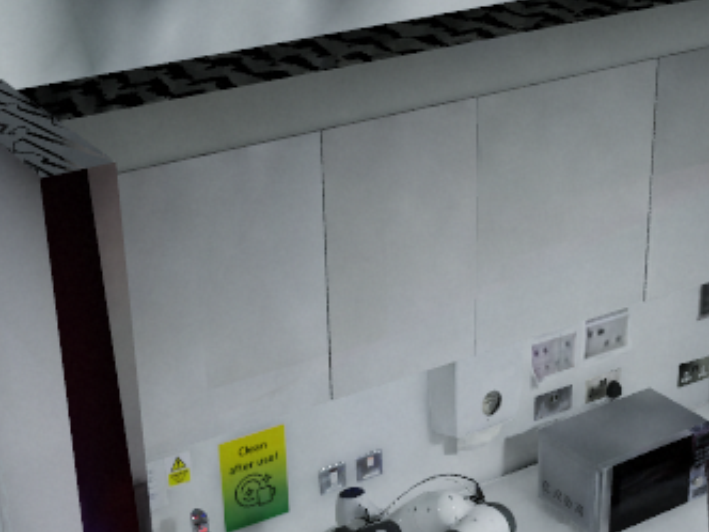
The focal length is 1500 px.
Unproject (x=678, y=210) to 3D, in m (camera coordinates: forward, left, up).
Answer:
(4.246, -0.919, 0.158)

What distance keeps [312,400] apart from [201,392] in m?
0.323

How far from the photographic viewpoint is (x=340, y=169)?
141.82 inches

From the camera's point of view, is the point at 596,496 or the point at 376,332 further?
the point at 596,496

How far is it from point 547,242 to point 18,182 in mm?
1559

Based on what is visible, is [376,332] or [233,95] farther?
[376,332]

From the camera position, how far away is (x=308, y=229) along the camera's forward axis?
3614mm

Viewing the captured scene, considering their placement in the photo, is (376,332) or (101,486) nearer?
(101,486)

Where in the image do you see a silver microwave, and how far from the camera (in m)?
(622,458), 4.249 m

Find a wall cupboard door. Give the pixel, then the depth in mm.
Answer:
(396, 191), 3710 mm

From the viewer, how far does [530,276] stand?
4041 mm

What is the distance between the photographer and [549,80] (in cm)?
385.7

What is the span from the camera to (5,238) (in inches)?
126.71

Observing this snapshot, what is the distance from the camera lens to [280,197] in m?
3.542

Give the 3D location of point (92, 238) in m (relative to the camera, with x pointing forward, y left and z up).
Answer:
(2.989, 0.518, 0.055)

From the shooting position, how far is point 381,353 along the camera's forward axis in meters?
3.860

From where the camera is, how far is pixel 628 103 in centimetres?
401.2

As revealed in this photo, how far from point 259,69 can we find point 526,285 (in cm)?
93.8

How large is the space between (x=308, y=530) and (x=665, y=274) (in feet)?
4.151
